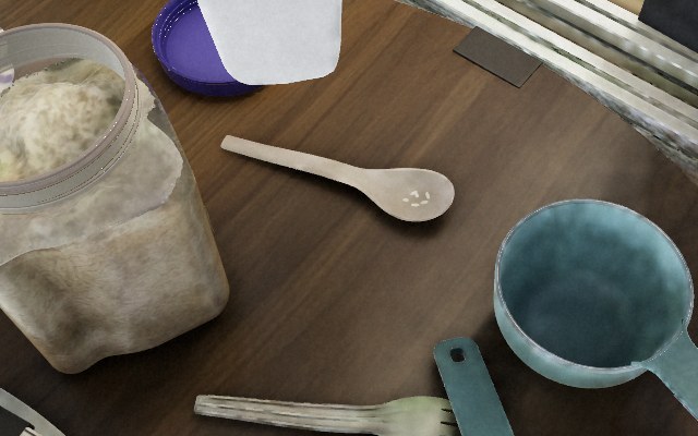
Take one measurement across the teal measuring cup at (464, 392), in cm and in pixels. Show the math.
Actual size ~ 2.3 cm
Edges: (449, 399), (492, 382)
Apparent size = sqrt((492 - 449)**2 + (399 - 382)**2) = 46 px
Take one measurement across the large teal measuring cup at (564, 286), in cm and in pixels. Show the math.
Actual size ~ 9.2 cm
Edges: (495, 268), (689, 320)
Apparent size = sqrt((689 - 495)**2 + (320 - 268)**2) = 201 px
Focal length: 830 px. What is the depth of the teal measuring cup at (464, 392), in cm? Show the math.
Distance = focal length * actual size / apparent size = 830 * 2.3 / 46 = 41.5 cm
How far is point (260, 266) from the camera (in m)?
0.464
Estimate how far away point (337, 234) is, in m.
0.474
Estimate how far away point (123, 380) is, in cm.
43.0
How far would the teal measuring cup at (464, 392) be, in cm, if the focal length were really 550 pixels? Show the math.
Distance = focal length * actual size / apparent size = 550 * 2.3 / 46 = 27.5 cm
